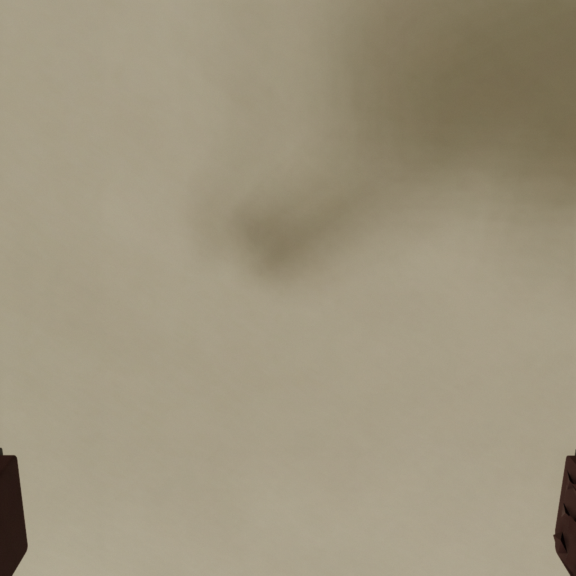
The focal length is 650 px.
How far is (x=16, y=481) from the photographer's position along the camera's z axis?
0.11 meters

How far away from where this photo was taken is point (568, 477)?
109mm

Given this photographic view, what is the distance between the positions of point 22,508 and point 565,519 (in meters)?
0.10

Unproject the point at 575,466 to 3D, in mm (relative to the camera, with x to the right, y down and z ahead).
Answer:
(48, 30, 109)

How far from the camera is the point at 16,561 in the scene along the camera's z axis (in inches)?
4.41

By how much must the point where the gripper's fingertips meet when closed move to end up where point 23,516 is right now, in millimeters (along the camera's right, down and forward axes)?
(-47, 3, 0)

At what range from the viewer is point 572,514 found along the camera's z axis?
0.360ft

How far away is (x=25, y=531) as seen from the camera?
4.56 inches

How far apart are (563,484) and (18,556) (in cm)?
9.6

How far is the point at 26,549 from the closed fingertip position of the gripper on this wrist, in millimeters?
48

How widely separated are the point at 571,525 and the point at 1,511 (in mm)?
94

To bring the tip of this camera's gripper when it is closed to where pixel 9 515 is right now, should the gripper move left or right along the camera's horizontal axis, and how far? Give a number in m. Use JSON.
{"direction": "left", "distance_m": 0.047}

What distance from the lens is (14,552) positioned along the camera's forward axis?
112 millimetres

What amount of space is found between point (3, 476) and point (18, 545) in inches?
0.59

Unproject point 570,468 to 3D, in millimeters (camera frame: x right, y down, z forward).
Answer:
(48, 31, 110)

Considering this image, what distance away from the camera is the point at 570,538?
0.11 meters

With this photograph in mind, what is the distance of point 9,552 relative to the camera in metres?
0.11

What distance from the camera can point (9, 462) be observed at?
110 millimetres

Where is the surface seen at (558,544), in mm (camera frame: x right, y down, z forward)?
(47, 45, 113)
